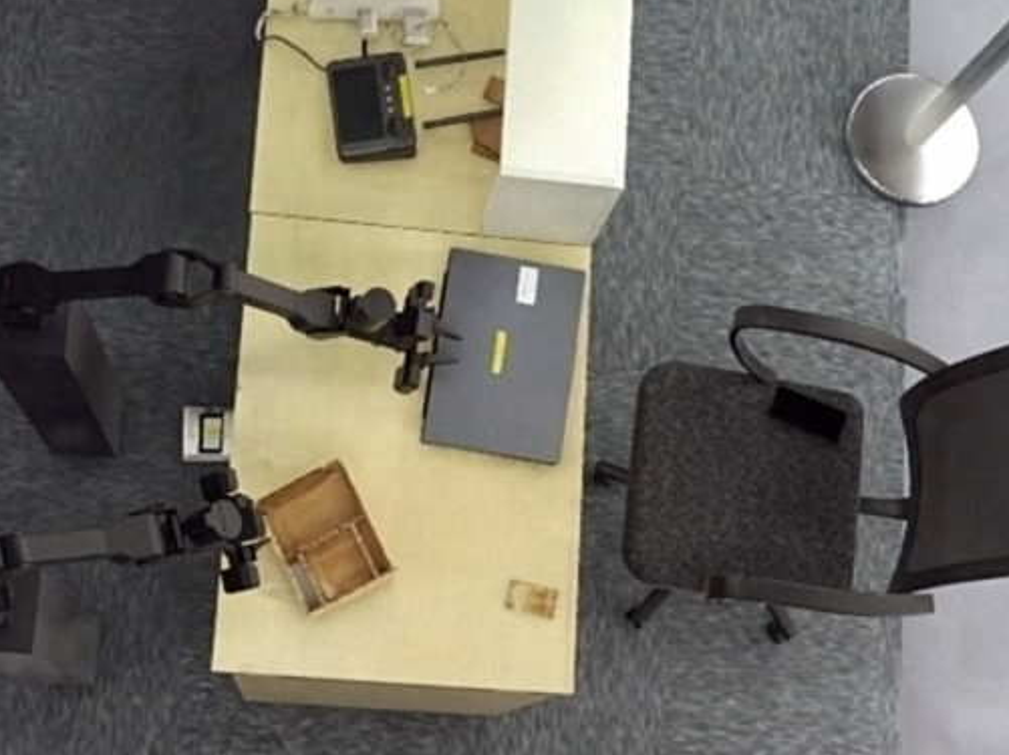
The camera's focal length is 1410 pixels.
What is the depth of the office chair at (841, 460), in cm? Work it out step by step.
True size: about 54.9 cm
Edges: (826, 611), (855, 322)
Size in pixels = sqrt((855 - 826)^2 + (611 - 322)^2) = 290 px
Distance from the camera = focal length * true size / size in pixels = 1410 * 54.9 / 290 = 266.9 cm
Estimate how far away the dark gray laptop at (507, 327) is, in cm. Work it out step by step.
True size: about 35.9 cm
Edges: (488, 454), (519, 257)
Size in pixels = sqrt((519 - 488)^2 + (454 - 257)^2) = 199 px
Distance from the camera = focal length * true size / size in pixels = 1410 * 35.9 / 199 = 254.4 cm
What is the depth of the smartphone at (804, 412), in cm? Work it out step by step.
True size: about 15.4 cm
Edges: (773, 400), (843, 429)
Size in pixels = sqrt((843 - 773)^2 + (429 - 400)^2) = 76 px
Distance from the camera = focal length * true size / size in pixels = 1410 * 15.4 / 76 = 285.7 cm
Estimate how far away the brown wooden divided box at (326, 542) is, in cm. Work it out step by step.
True size: about 21.5 cm
Edges: (296, 480), (354, 597)
Size in pixels = sqrt((354 - 296)^2 + (597 - 480)^2) = 131 px
Distance from the camera = focal length * true size / size in pixels = 1410 * 21.5 / 131 = 231.4 cm
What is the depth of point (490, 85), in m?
2.549
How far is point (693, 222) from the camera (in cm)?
336.4
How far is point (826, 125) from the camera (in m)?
3.451
